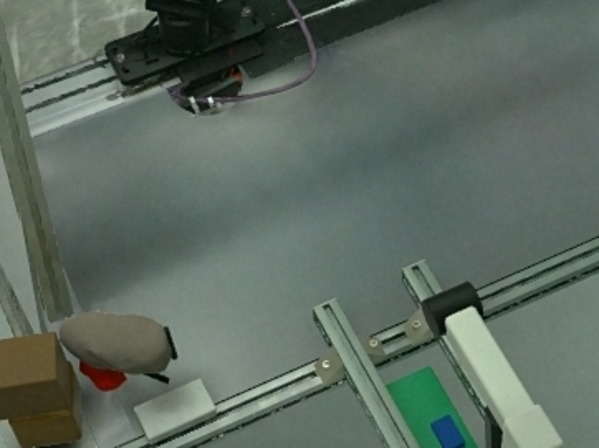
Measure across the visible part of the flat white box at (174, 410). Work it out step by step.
True span ≈ 8.3 cm
Edge pixels: (140, 426), (210, 395)
Apparent span = √((210 − 140)² + (426 − 395)²) = 77 px
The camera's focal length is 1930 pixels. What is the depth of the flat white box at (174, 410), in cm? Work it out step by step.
Distance = focal length × true span / apparent span = 1930 × 8.3 / 77 = 208.0 cm
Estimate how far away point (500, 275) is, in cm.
228.3
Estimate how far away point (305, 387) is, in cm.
218.3
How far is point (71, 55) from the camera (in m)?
2.499
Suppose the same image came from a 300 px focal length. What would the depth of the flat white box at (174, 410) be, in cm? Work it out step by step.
Distance = focal length × true span / apparent span = 300 × 8.3 / 77 = 32.3 cm
